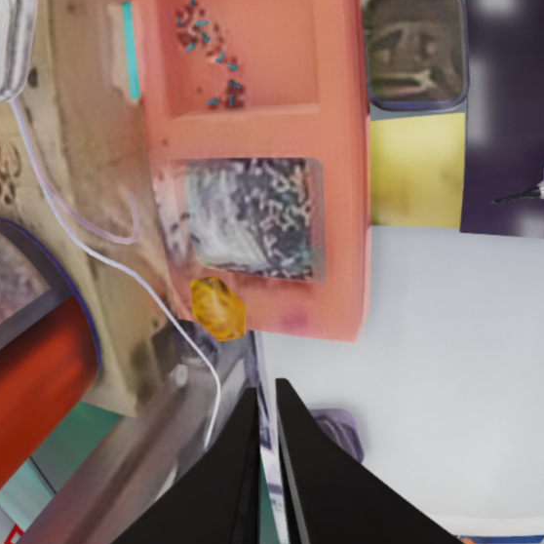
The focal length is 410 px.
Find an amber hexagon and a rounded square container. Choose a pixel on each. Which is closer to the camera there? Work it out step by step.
Amber hexagon: at (216, 295), depth ≈ 16.9 cm
Rounded square container: at (398, 62), depth ≈ 13.7 cm
Depths: 13.7 < 16.9
Closer: rounded square container
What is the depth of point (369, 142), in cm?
15.3
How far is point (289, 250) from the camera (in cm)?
16.2
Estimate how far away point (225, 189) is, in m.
0.16
